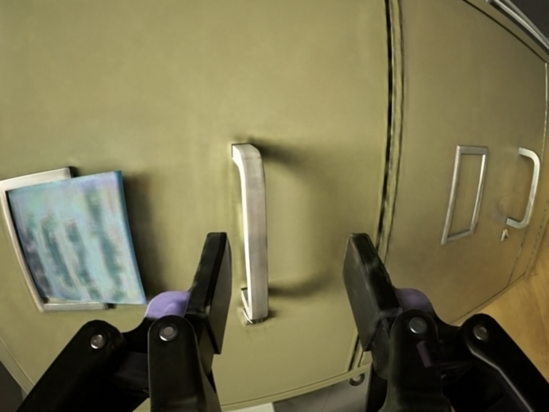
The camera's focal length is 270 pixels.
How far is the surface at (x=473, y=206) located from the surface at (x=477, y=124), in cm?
about 7.9cm
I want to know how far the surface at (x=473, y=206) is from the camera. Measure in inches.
about 8.4in
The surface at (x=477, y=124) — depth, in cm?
about 18.4cm
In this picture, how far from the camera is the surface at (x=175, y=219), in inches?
about 5.4in
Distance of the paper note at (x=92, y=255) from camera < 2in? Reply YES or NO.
NO
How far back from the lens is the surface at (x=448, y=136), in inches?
about 7.0in
